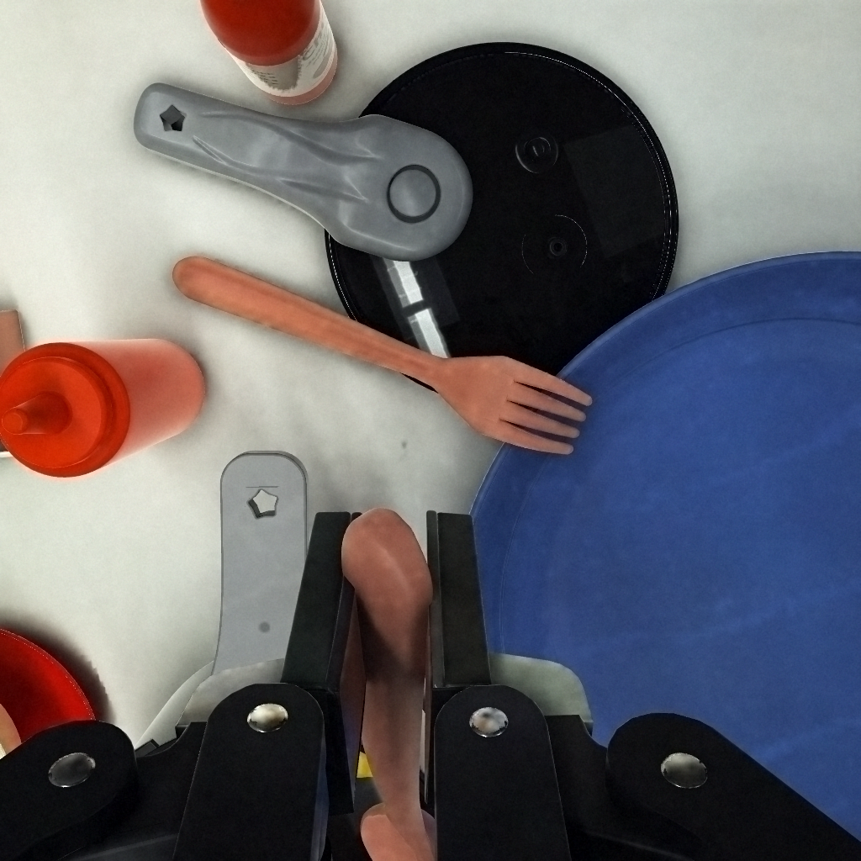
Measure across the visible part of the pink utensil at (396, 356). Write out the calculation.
Real span ≈ 12.8 cm
Opposite edges: (173, 268), (522, 406)
Span in pixels = √((522 - 173)² + (406 - 268)²) = 375 px
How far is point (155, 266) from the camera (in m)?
0.31
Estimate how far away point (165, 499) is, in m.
0.32
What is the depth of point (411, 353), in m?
0.28
